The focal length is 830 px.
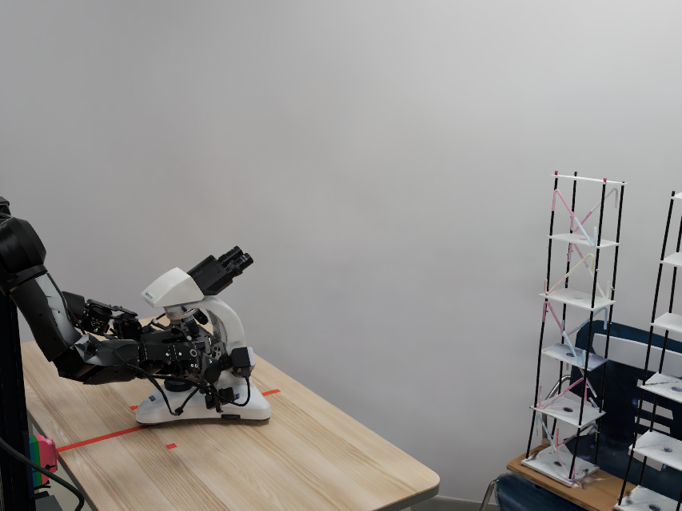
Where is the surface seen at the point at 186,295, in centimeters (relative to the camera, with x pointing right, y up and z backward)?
(-33.1, -8.7, -177.5)

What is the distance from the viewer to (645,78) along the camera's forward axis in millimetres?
2265

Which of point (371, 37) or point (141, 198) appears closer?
point (371, 37)

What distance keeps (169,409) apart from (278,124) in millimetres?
1283

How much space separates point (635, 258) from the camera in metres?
2.397

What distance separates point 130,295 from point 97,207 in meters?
0.320

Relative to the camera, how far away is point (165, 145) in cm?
268.4

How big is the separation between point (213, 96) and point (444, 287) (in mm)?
937

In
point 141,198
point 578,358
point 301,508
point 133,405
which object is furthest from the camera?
point 141,198

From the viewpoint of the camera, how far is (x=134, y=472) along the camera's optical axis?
1652 mm

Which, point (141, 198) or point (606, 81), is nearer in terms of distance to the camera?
point (606, 81)

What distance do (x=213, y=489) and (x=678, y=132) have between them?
1.568m

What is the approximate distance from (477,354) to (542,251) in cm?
38.8

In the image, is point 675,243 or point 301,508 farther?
point 675,243

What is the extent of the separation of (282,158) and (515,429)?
1.129 meters

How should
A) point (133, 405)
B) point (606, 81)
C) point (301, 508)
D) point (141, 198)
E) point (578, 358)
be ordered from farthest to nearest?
point (141, 198)
point (606, 81)
point (578, 358)
point (133, 405)
point (301, 508)

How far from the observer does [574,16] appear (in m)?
2.269

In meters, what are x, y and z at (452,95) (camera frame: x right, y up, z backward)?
(0.322, 0.465, -2.409)

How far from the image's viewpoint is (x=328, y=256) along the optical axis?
2.640 meters

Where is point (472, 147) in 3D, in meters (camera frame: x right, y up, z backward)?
(0.384, 0.317, -2.433)

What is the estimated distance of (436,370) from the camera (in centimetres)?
264.7

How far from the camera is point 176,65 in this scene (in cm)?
260.3

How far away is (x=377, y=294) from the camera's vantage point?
263.0 cm
